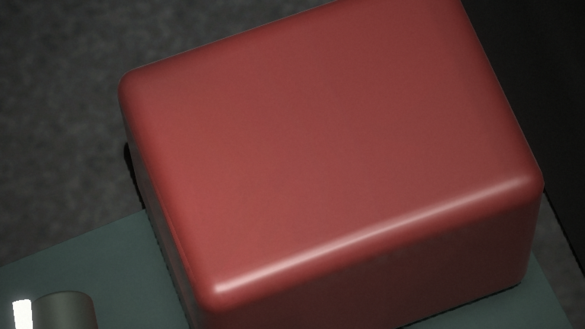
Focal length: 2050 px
- viewer distance to the red box at x=438, y=207: 0.519 meters
- camera range to the spot at pixel x=423, y=194: 0.520 meters
- viewer distance to the spot at pixel x=289, y=77: 0.535 meters
